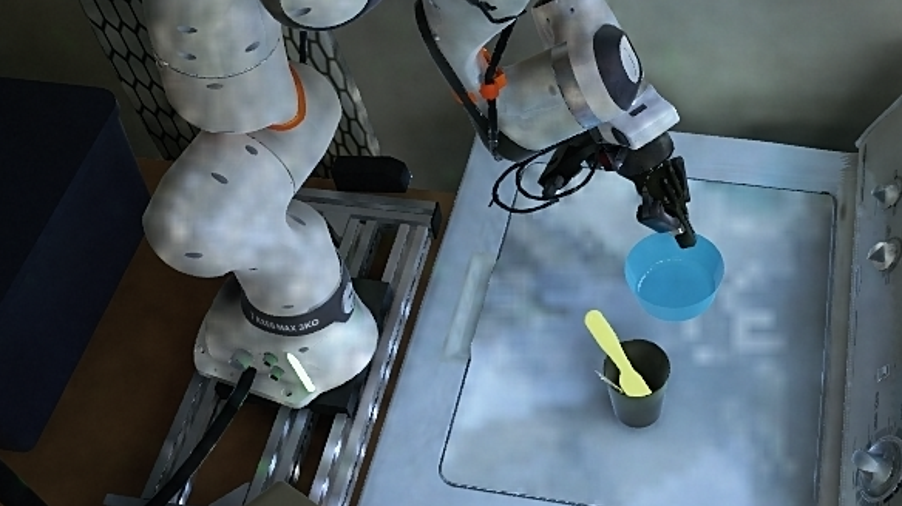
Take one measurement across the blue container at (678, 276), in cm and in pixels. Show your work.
Actual span: about 11.7 cm
Edge pixels: (625, 276), (722, 276)
Apparent span = 722 - 625 = 97 px
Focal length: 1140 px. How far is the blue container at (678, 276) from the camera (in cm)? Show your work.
Distance from the camera = focal length * actual span / apparent span = 1140 * 11.7 / 97 = 137.5 cm
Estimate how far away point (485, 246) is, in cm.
154.8
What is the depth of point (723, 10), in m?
1.538
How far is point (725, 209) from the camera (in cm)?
155.9
